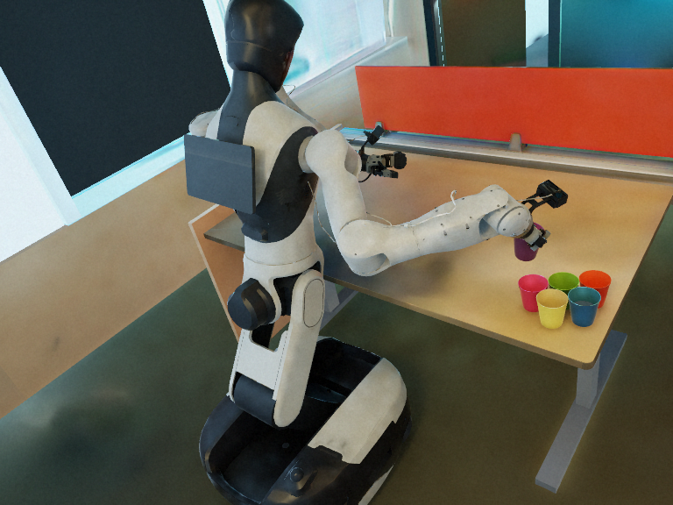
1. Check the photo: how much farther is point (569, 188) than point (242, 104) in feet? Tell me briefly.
Roughly 1.9 feet.
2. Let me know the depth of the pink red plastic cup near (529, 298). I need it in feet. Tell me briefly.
Somewhere near 4.8 feet.
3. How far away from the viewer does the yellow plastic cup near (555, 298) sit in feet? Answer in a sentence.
I'd estimate 4.7 feet.
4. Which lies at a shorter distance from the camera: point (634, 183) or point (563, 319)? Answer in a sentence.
Point (563, 319) sits closer.
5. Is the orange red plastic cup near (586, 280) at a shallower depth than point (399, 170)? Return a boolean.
true
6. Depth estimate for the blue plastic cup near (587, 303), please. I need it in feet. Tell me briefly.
Roughly 4.7 feet.
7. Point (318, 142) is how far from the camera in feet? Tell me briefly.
Close to 4.4 feet.
